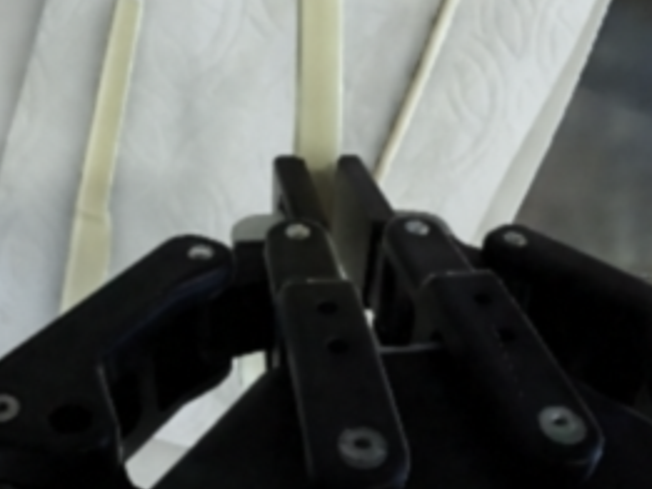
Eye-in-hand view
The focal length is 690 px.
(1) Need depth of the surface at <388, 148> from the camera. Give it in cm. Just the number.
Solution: 24.4
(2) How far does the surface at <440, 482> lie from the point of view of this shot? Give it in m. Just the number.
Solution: 0.080
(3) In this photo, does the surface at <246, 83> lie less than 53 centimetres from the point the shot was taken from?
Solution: yes
